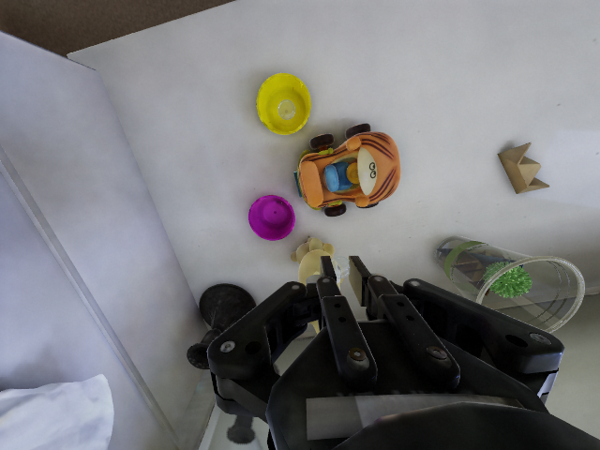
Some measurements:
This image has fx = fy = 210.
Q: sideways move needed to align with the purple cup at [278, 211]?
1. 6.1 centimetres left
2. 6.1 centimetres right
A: 1. 6.1 centimetres left
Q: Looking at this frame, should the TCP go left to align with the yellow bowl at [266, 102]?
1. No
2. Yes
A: 2. Yes
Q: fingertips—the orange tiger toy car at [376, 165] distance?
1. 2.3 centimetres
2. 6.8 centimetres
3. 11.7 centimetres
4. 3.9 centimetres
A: 3. 11.7 centimetres
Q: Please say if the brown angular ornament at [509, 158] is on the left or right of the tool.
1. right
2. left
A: 1. right
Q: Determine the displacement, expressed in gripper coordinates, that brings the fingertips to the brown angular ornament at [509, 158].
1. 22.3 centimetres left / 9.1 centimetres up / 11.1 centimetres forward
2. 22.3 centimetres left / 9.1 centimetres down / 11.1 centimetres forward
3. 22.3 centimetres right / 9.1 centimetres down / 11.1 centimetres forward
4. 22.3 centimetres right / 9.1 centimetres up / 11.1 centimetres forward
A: 4. 22.3 centimetres right / 9.1 centimetres up / 11.1 centimetres forward
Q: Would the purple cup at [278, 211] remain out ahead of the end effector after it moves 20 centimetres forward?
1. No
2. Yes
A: 1. No
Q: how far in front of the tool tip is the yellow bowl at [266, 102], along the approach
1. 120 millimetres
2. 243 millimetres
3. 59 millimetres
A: 1. 120 millimetres
